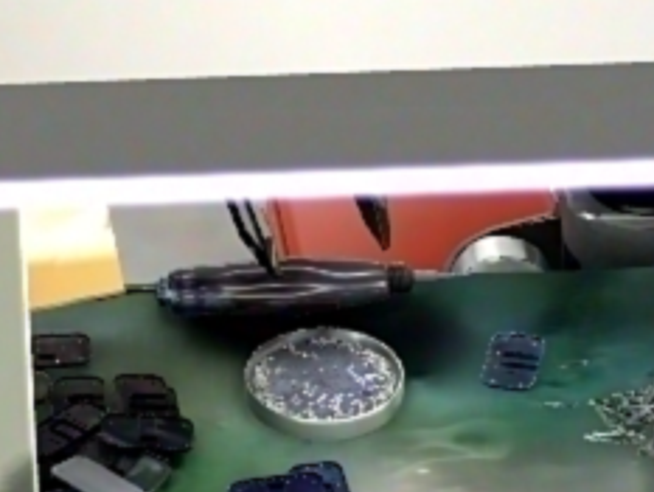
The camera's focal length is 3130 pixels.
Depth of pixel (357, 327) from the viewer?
2.43 m.
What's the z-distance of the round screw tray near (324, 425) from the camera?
2.31 m.
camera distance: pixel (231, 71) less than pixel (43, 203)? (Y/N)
Y.
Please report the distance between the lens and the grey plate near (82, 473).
2.25 m.
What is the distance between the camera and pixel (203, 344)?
2.42 m.
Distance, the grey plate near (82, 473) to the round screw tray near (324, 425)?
0.19 m.
